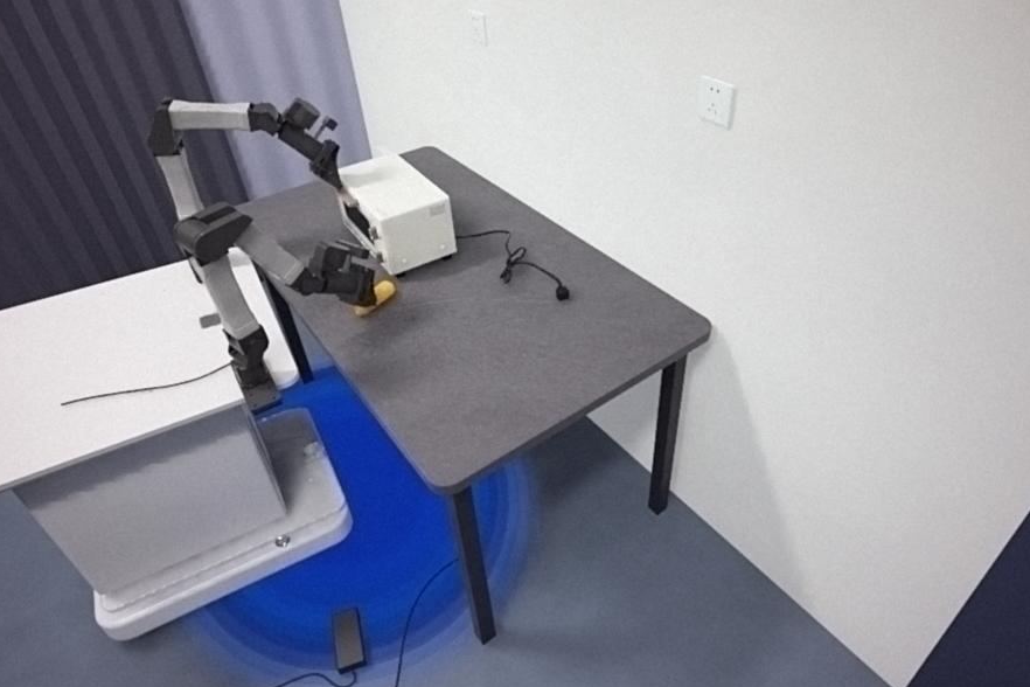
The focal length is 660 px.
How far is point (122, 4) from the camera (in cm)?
236.2
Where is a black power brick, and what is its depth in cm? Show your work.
Location: (346, 652)
Edge pixels: (344, 609), (352, 670)
Span in pixels = sqrt((352 - 344)**2 + (670 - 609)**2) = 62 px
Physical span ~ 16.2 cm
Depth = focal length * physical span / span in pixels = 660 * 16.2 / 62 = 172.5 cm
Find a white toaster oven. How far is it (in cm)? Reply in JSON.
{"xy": [408, 212], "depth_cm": 173.0}
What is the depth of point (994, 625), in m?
1.340
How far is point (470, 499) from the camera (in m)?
1.421
